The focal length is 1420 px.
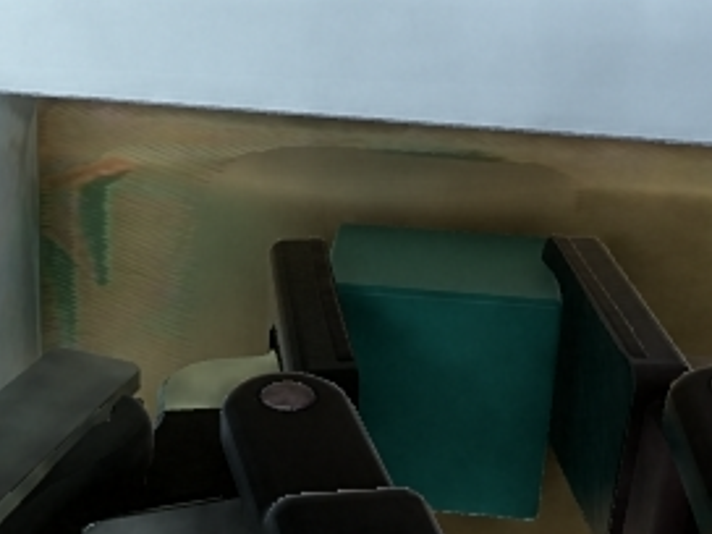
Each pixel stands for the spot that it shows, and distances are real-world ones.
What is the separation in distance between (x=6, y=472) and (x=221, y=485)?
23 mm

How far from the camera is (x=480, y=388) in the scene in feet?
0.527

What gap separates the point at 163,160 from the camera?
0.603ft

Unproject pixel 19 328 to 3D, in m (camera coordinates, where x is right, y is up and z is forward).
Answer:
(-0.044, -0.008, 0.183)

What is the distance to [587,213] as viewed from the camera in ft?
0.596

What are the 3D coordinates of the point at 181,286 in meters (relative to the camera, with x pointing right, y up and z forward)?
(-0.023, -0.003, 0.189)

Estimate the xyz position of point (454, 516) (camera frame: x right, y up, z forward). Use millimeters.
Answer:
(13, -35, 196)

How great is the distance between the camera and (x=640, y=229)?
18.2 cm

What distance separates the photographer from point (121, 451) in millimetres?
114

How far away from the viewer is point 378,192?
7.20 inches

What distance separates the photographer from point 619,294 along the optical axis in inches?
6.06

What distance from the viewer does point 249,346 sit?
0.626 ft

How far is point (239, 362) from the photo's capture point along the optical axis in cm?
14.3
